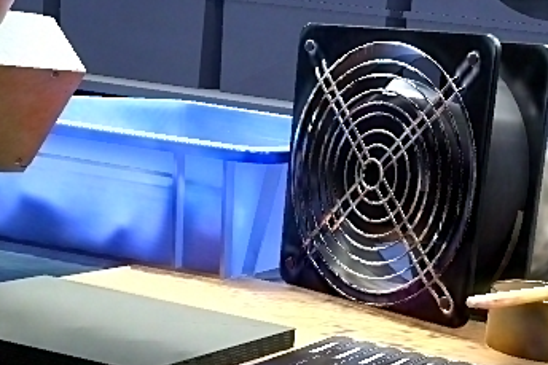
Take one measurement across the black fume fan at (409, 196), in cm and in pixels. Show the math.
True size ≈ 16.3 cm
Edges: (395, 313), (430, 30)
Size in pixels = √((430 - 395)² + (313 - 30)²) = 285 px
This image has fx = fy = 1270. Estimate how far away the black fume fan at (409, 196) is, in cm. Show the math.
Depth = focal length · true size / size in pixels = 1270 · 16.3 / 285 = 72.6 cm
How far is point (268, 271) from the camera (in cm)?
87.4
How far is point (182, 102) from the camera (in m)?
1.261
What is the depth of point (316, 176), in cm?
81.1
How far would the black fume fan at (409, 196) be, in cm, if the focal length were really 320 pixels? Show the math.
Depth = focal length · true size / size in pixels = 320 · 16.3 / 285 = 18.3 cm
